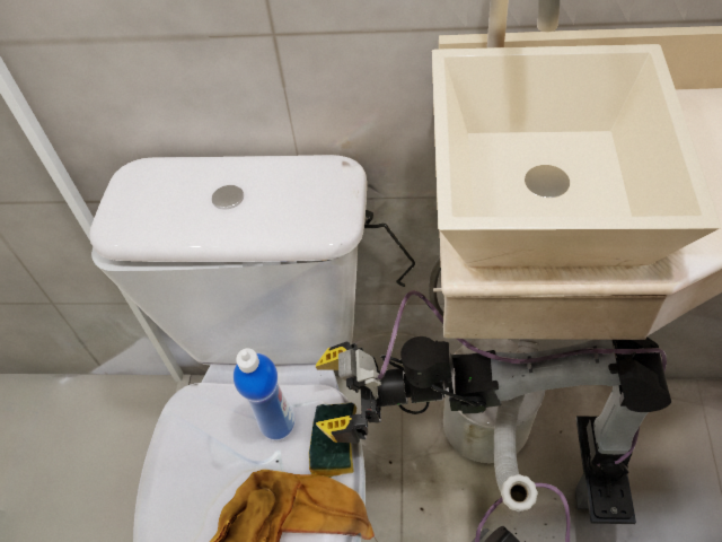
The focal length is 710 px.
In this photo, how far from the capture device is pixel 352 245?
100.6 centimetres

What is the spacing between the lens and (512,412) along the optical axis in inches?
47.52

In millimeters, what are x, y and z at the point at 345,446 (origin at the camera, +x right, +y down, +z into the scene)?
(-25, 287, 1159)

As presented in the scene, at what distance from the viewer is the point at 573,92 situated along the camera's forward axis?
0.892m

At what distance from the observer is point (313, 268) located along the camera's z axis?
102.6 cm

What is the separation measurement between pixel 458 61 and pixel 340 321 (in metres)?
0.484

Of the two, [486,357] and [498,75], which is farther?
[486,357]

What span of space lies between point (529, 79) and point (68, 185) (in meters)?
0.778

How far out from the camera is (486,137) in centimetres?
92.4

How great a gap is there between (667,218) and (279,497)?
72.3cm

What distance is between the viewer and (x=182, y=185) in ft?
3.536

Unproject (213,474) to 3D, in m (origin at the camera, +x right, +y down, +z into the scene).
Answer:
(-0.246, 0.340, 1.180)

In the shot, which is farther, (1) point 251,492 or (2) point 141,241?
(1) point 251,492

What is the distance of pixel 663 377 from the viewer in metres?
1.040

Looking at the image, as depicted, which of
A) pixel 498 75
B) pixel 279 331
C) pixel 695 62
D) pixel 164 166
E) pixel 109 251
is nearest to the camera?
pixel 498 75

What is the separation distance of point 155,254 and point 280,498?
1.409ft

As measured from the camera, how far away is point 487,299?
32.57 inches

